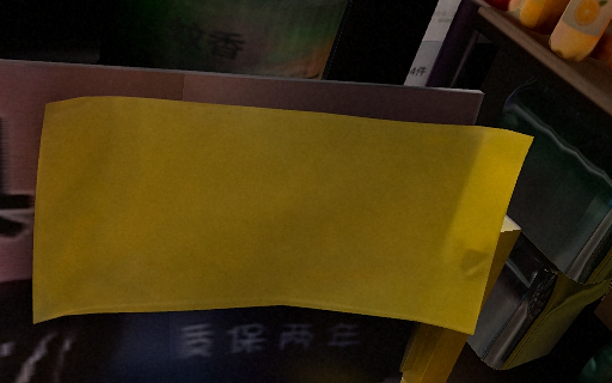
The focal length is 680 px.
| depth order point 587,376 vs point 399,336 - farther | Point 587,376 |
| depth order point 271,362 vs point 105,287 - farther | Point 271,362 |
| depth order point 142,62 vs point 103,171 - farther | Point 142,62 |
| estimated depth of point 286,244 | 306 mm |
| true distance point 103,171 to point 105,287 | 59 mm |
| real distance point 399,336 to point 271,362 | 71 mm |
